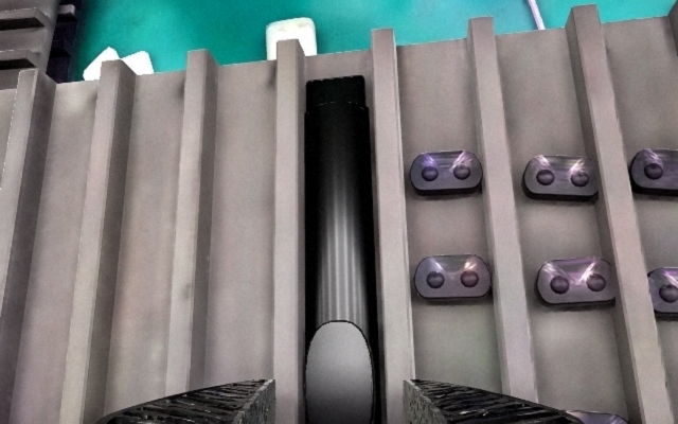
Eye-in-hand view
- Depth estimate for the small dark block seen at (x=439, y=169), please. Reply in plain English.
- It's roughly 7.3 inches from the lens.
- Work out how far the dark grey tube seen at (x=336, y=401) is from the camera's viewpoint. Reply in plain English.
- 6.6 inches from the camera.
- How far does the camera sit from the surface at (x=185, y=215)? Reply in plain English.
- 7.5 inches, roughly.
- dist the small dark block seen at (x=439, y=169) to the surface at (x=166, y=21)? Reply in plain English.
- They're about 14.2 inches apart.
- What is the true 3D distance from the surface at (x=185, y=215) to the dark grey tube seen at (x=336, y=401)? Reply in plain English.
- Estimated: 2.9 inches.
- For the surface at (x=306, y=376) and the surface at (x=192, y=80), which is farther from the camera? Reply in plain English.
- The surface at (x=192, y=80) is further away.
